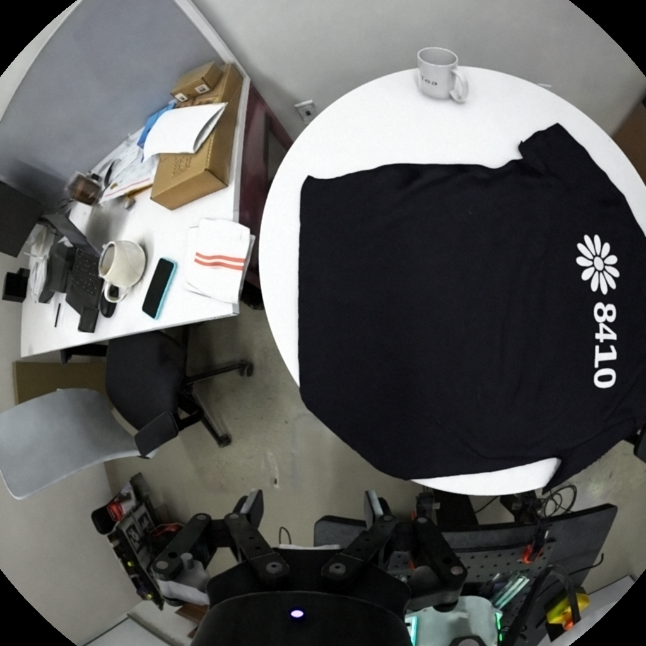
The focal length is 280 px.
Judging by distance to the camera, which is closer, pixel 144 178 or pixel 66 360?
pixel 144 178

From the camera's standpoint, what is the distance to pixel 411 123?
0.439 meters

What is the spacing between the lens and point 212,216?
1.817 ft

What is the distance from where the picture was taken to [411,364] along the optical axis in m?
0.406

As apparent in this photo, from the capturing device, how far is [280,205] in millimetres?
501

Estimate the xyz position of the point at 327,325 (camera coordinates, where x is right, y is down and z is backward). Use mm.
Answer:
(7, 4, -449)

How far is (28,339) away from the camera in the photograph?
37.51 inches

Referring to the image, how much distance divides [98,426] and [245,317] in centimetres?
85.1

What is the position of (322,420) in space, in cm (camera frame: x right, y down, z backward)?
(-0.2, 16.1, -44.2)

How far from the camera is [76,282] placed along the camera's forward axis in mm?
722

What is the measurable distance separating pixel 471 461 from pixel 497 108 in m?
0.687

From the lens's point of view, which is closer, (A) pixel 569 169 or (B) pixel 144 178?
(A) pixel 569 169

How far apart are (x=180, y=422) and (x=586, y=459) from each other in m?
0.913

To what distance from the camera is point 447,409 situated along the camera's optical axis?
0.380 m

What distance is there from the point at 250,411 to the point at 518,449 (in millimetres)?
1199

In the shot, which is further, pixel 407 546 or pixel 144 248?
pixel 144 248

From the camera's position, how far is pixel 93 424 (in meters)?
0.726

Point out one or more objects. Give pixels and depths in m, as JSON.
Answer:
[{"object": "white paper", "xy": [200, 122], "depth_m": 0.473}, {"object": "desk chair", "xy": [58, 422], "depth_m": 0.630}, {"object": "cream mug", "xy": [113, 267], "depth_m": 0.515}, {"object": "white folded cloth", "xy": [217, 255], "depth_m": 0.504}, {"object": "teal phone", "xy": [160, 278], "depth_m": 0.571}, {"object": "long brown cardboard box", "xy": [195, 182], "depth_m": 0.504}]
